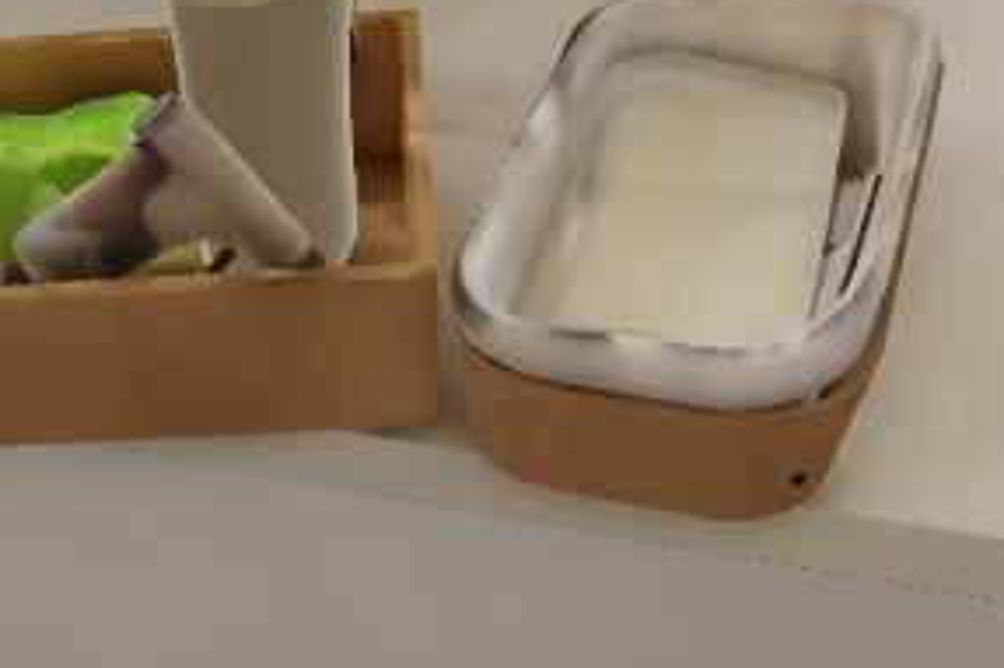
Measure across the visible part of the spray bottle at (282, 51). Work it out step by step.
True size ≈ 6.2 cm
Opposite edges: (175, 60), (356, 45)
Size in the image = sqrt((356 - 175)^2 + (60 - 45)^2) = 182 px
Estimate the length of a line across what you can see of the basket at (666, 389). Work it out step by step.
True size ≈ 13.3 cm
Opposite edges: (486, 193), (898, 282)
Size in the image = sqrt((898 - 486)^2 + (282 - 193)^2) = 422 px
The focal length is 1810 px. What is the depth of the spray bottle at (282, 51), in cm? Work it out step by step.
Distance = focal length * true size / size in the image = 1810 * 6.2 / 182 = 61.7 cm
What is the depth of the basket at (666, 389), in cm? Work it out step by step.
Distance = focal length * true size / size in the image = 1810 * 13.3 / 422 = 57.0 cm
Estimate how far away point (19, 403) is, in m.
0.621
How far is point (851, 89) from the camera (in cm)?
67.9
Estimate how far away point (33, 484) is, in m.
0.706
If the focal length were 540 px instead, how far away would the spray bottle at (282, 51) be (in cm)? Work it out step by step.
Distance = focal length * true size / size in the image = 540 * 6.2 / 182 = 18.4 cm
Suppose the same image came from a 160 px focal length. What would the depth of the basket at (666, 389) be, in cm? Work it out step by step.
Distance = focal length * true size / size in the image = 160 * 13.3 / 422 = 5.0 cm
